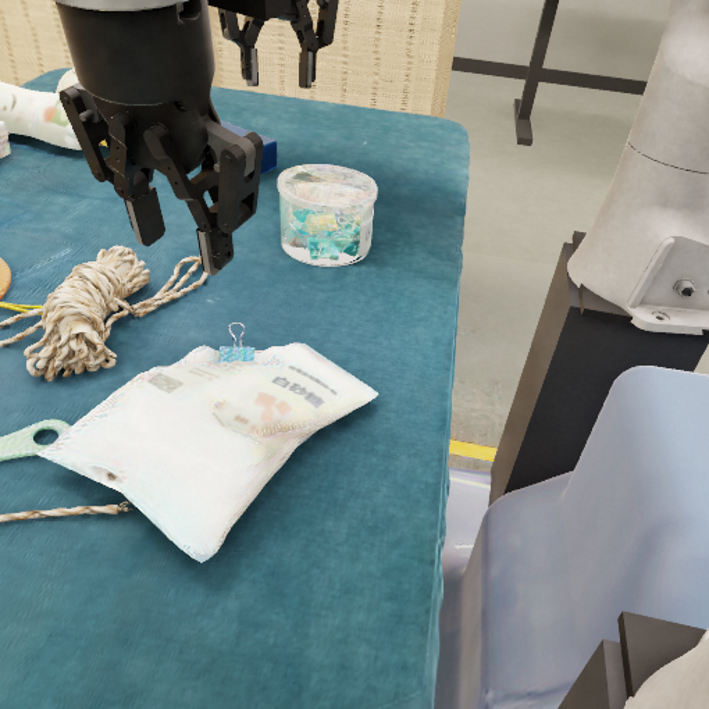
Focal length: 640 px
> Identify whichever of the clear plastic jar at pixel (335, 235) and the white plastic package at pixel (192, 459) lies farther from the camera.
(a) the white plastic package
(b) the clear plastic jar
b
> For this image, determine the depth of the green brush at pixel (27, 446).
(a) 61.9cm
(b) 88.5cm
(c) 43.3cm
c
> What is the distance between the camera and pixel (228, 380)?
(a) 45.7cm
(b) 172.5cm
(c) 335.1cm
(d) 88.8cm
a
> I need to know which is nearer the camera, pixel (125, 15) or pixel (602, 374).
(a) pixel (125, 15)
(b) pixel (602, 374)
a
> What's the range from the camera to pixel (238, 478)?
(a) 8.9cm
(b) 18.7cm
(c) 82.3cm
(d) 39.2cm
d
